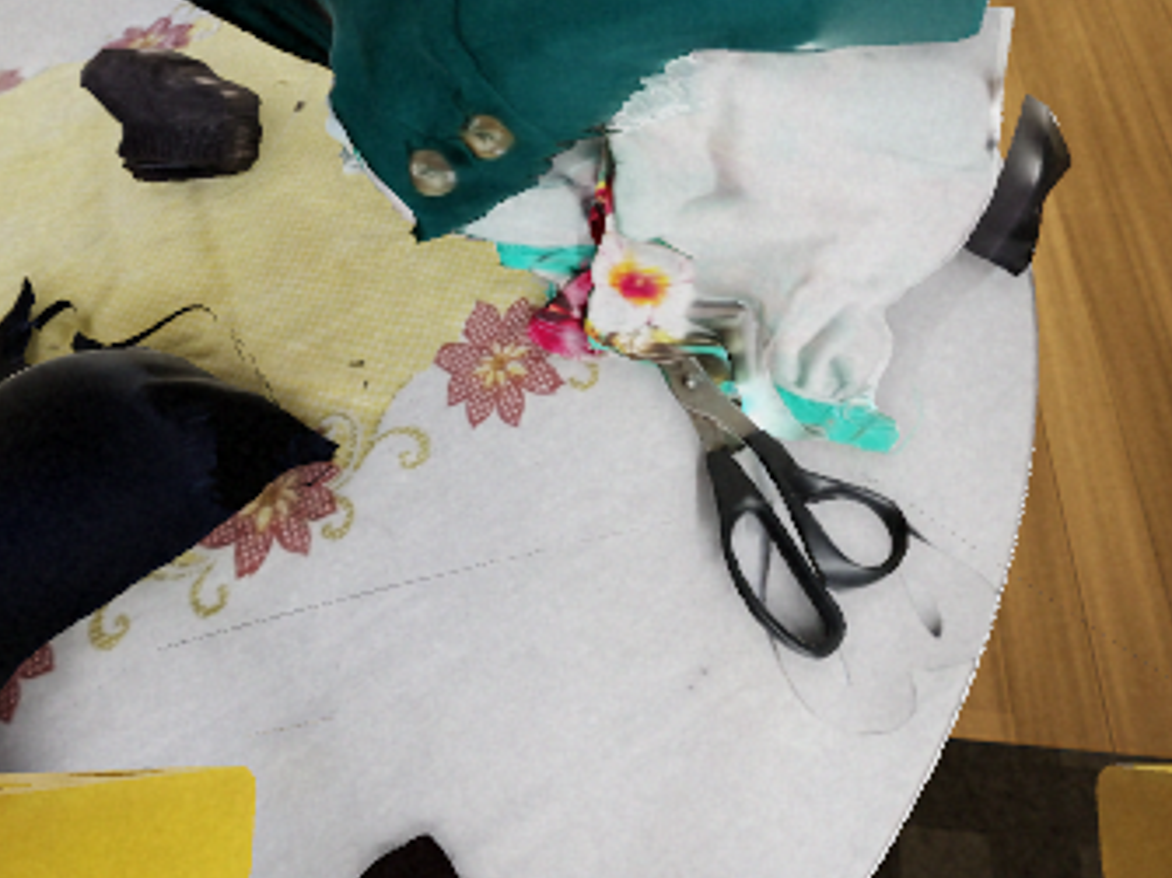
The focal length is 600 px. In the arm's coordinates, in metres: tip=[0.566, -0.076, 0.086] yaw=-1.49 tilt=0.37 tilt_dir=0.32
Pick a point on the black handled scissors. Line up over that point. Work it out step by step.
Black handled scissors: pixel (729, 439)
Going straight down, the gripper lands at: (699, 740)
Error right in the image ≈ 0.017 m
Error up in the image ≈ 0.113 m
Image right, in the arm's axes = (cos(yaw), sin(yaw)) = (cos(-1.49), sin(-1.49)) = (0.081, -0.997)
Image up, in the arm's axes = (-sin(yaw), cos(yaw)) = (0.997, 0.081)
Move = error right × image right + error up × image up = 0.017 × (0.081, -0.997) + 0.113 × (0.997, 0.081) = (0.114, -0.008) m
New position = tip + move = (0.566, -0.076) + (0.114, -0.008) = (0.680, -0.084) m
Length of the move = √(0.114² + (-0.008)²) = 0.114 m
Already lined up (within 0.02 m)? 0.114 ≥ 0.02, so no
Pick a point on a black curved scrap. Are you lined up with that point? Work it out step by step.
Black curved scrap: pixel (1016, 204)
Going straight down, the gripper lands at: (699, 740)
Error right in the image ≈ 0.151 m
Error up in the image ≈ 0.214 m
Image right, in the arm's axes = (cos(yaw), sin(yaw)) = (cos(-1.49), sin(-1.49)) = (0.081, -0.997)
Image up, in the arm's axes = (-sin(yaw), cos(yaw)) = (0.997, 0.081)
Move = error right × image right + error up × image up = 0.151 × (0.081, -0.997) + 0.214 × (0.997, 0.081) = (0.226, -0.133) m
New position = tip + move = (0.566, -0.076) + (0.226, -0.133) = (0.792, -0.209) m
Length of the move = √(0.226² + (-0.133)²) = 0.262 m
Lined up (within 0.02 m)? 0.262 ≥ 0.02, so no
